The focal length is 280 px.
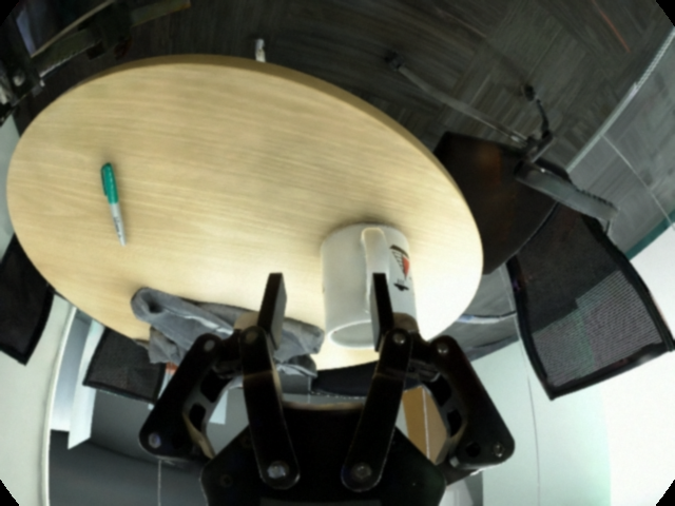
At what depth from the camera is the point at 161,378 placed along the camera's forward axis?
119.1cm

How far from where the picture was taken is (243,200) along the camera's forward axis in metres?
0.250

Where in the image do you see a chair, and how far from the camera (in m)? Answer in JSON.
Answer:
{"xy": [601, 313], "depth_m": 0.467}

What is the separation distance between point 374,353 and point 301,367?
253mm

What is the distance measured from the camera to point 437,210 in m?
0.266

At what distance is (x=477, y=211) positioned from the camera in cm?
59.2

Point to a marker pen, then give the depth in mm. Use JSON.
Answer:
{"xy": [114, 209], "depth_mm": 228}

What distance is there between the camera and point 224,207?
0.838ft

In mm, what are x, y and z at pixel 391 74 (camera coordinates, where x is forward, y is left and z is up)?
(786, -180, 592)

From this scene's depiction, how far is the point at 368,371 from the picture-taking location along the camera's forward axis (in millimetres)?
1144

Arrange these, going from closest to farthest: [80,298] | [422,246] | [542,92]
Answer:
[422,246], [80,298], [542,92]

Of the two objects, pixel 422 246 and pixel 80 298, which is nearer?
pixel 422 246

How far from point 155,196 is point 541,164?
68.1cm

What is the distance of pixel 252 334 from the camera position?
0.111 meters

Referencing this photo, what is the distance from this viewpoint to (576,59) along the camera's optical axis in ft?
1.960

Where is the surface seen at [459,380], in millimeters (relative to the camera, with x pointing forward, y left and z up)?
(93, -47, -49)

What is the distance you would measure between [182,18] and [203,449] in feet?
3.422

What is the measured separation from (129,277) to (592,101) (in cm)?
163.2

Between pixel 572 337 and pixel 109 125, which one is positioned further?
pixel 572 337
